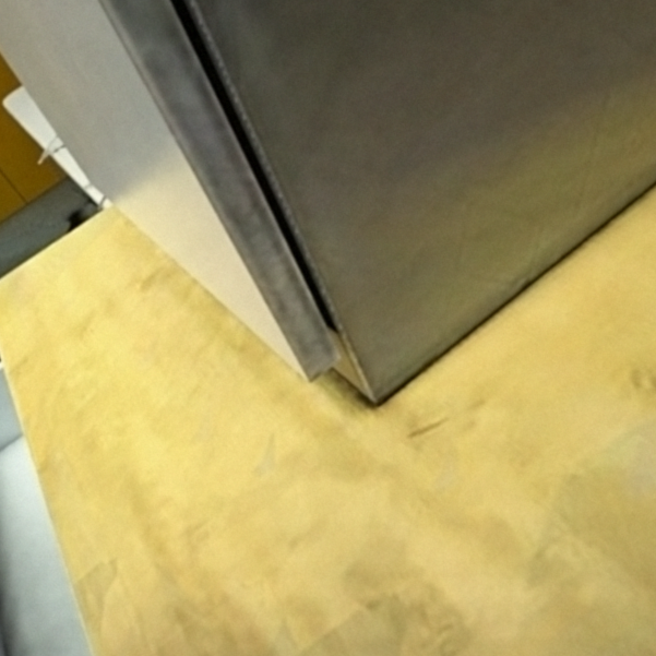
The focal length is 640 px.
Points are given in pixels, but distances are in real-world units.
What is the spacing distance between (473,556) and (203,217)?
0.184m

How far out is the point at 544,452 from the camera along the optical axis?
0.970 ft

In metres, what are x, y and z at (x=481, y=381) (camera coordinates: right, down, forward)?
(0.080, 0.029, 0.338)

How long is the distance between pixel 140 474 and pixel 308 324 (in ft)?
0.516

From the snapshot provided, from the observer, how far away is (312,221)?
27.5cm

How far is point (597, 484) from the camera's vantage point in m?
0.276

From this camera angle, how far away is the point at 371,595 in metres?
0.271

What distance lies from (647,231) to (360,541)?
0.238 m

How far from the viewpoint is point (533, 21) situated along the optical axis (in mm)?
297

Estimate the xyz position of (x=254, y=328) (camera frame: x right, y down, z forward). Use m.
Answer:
(-0.039, 0.001, 0.345)

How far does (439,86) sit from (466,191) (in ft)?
0.173

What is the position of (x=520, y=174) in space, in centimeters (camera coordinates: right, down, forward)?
(9.4, -7.4, 33.3)

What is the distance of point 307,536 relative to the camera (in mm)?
304

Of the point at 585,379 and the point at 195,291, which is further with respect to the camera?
the point at 195,291

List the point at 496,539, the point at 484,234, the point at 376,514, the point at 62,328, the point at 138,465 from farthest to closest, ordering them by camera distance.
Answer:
the point at 62,328 > the point at 138,465 > the point at 484,234 > the point at 376,514 > the point at 496,539

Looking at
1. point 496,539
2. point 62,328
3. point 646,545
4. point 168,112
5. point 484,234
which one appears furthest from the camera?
point 62,328

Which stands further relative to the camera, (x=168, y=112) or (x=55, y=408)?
(x=55, y=408)

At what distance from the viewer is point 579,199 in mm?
367

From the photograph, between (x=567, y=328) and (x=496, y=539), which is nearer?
(x=496, y=539)

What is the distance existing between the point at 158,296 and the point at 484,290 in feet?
0.879

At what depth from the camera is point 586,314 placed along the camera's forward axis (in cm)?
34.7

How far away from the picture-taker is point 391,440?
0.330m

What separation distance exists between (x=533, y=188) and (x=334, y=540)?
20.3cm
